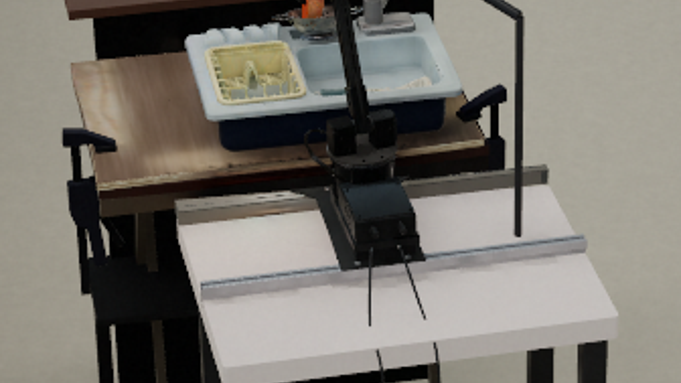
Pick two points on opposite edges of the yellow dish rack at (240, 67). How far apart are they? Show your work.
Actual size ≈ 13.3 cm
Edge pixels: (210, 77), (297, 68)
Size in pixels = √((297 − 210)² + (77 − 68)²) = 87 px
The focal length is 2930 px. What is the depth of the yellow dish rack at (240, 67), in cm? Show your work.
Depth = focal length × actual size ÷ size in pixels = 2930 × 13.3 ÷ 87 = 447.9 cm
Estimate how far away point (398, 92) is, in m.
4.391
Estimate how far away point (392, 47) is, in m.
4.565
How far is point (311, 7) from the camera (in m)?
4.517
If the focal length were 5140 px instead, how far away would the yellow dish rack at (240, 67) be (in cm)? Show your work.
Depth = focal length × actual size ÷ size in pixels = 5140 × 13.3 ÷ 87 = 785.8 cm
